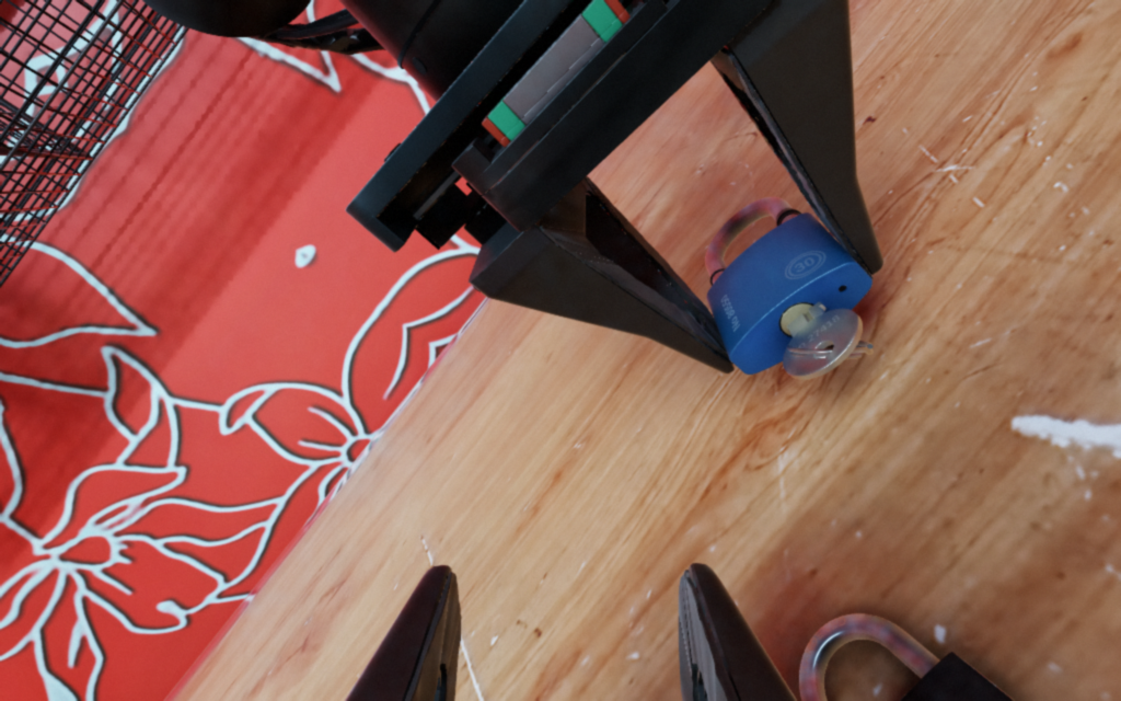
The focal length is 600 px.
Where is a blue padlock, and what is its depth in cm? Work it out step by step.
Pixel: (817, 262)
Edges: (715, 319), (830, 234)
Size in the image = √((830 - 715)² + (319 - 234)²) = 143 px
Physical size ≈ 3.6 cm
Depth = focal length × physical size / size in the image = 600 × 3.6 / 143 = 15.1 cm
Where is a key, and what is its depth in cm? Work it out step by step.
Pixel: (808, 352)
Edges: (784, 354), (861, 321)
Size in the image = √((861 - 784)² + (354 - 321)²) = 84 px
Physical size ≈ 1.9 cm
Depth = focal length × physical size / size in the image = 600 × 1.9 / 84 = 13.6 cm
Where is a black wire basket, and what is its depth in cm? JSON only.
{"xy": [15, 150], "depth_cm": 29.4}
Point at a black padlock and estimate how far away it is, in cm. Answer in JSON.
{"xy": [946, 687], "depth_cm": 10.3}
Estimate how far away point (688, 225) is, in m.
0.305
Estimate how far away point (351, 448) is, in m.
0.531
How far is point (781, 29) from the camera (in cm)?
9.9
